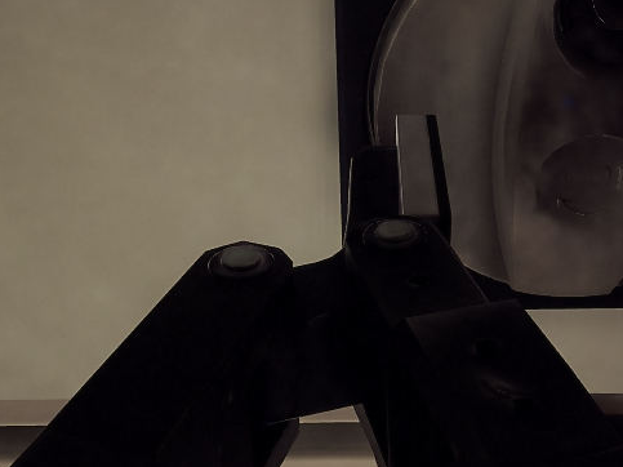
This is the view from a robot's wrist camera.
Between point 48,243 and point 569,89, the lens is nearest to point 569,89.
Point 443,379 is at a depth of 9 centimetres.
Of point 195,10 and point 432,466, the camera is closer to point 432,466.
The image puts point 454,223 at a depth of 19 centimetres.
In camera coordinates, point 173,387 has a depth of 10 centimetres.
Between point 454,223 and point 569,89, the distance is 4 centimetres.
